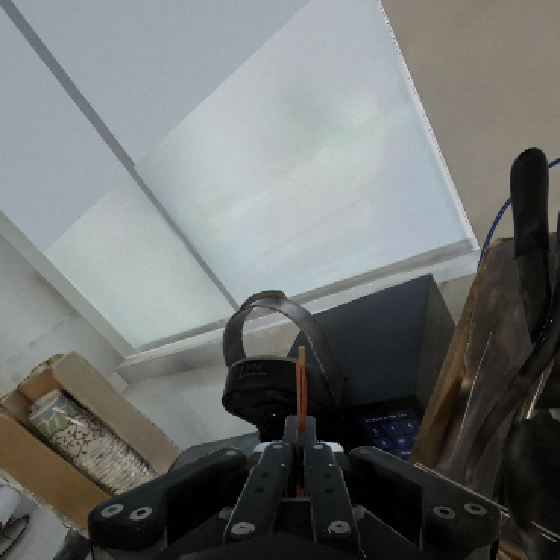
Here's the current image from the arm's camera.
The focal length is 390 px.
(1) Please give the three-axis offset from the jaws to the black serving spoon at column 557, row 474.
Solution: 5.9 inches to the right, 1.3 inches down and 0.6 inches forward to reach the black serving spoon at column 557, row 474.
